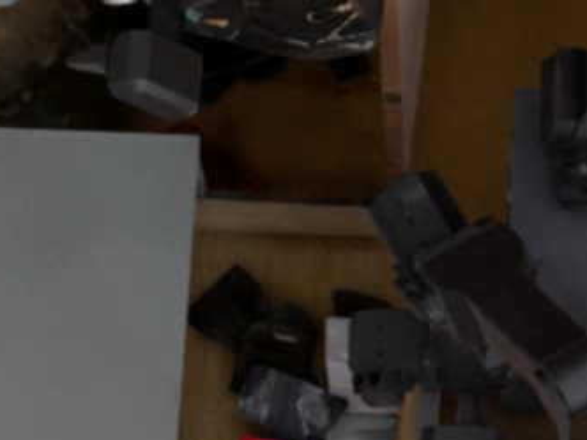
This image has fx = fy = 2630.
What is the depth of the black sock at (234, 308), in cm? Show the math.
Physical span ≈ 6.0 cm
Endpoints: (206, 337), (258, 284)
Apparent span = √((258 - 206)² + (337 - 284)²) = 74 px
Distance = focal length × physical span / apparent span = 2630 × 6.0 / 74 = 213.2 cm
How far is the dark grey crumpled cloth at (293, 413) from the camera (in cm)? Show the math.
Physical span ≈ 7.6 cm
Endpoints: (240, 394), (332, 428)
Apparent span = √((332 - 240)² + (428 - 394)²) = 98 px
Distance = focal length × physical span / apparent span = 2630 × 7.6 / 98 = 204.0 cm
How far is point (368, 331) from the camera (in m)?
1.856
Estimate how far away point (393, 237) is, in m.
1.792
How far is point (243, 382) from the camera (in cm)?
206.4
